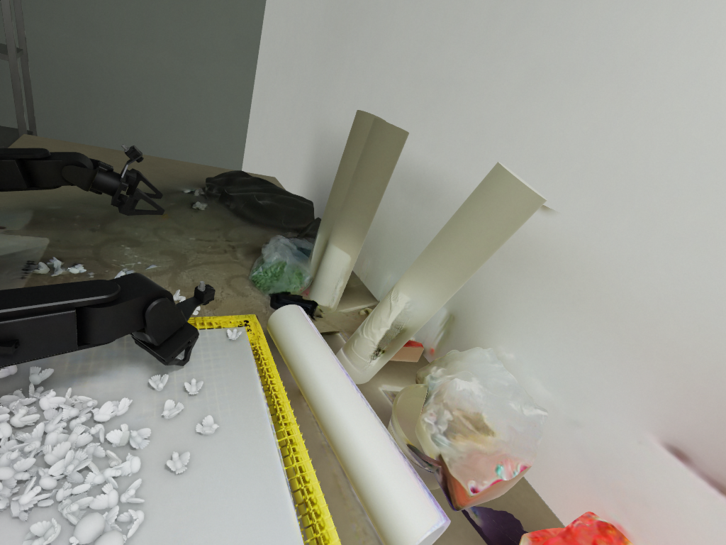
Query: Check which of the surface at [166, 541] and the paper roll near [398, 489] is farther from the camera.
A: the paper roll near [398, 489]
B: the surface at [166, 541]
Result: A
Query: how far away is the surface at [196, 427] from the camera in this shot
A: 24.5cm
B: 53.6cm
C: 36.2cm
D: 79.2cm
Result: B
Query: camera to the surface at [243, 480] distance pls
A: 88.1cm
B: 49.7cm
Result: B
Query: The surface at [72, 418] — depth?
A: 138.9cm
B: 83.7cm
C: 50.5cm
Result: C
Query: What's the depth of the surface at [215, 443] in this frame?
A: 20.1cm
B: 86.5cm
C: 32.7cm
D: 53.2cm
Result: D
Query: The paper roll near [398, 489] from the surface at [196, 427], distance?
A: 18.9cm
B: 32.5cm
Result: B
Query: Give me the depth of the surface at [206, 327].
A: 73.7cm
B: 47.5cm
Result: A
